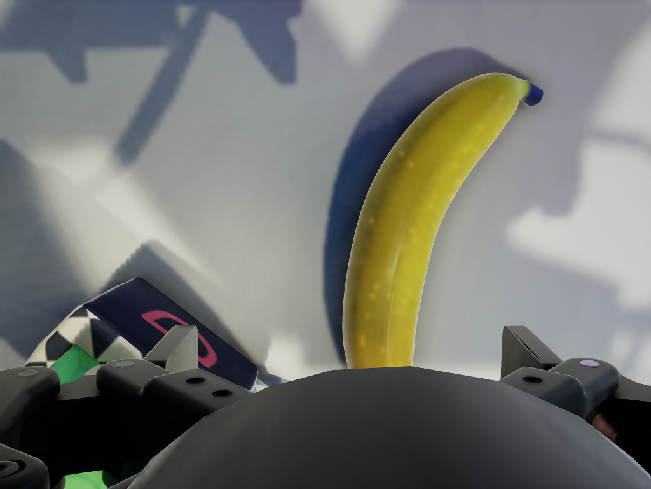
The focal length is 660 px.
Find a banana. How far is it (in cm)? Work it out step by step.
Location: (446, 135)
Endpoints: (347, 366), (489, 73)
Size in pixels = √((489 − 347)² + (366 − 73)²) = 326 px
Real size ≈ 14.8 cm
Distance = focal length × real size / size in pixels = 660 × 14.8 / 326 = 30.0 cm
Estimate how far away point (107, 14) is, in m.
0.315
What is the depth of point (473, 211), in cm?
33.0
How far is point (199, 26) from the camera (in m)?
0.316
